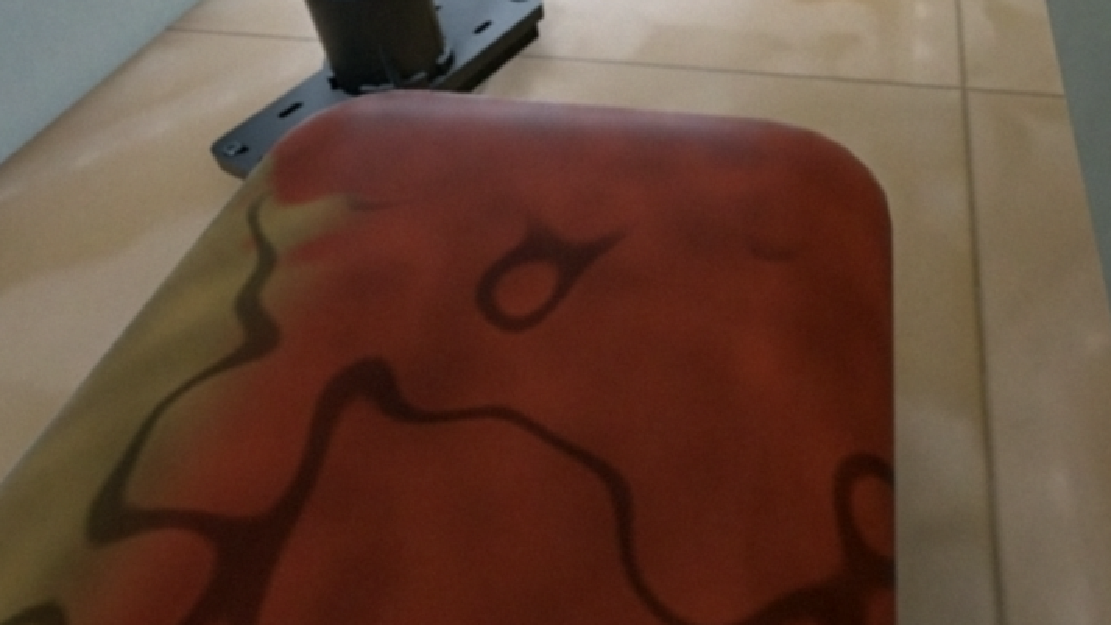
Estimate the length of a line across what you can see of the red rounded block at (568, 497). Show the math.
Real size ≈ 20.2 cm
Edge pixels: (102, 356), (898, 597)
Apparent size = √((898 - 102)² + (597 - 356)²) = 832 px
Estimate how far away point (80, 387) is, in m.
0.209
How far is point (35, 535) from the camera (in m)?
0.173
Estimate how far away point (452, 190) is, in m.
0.241
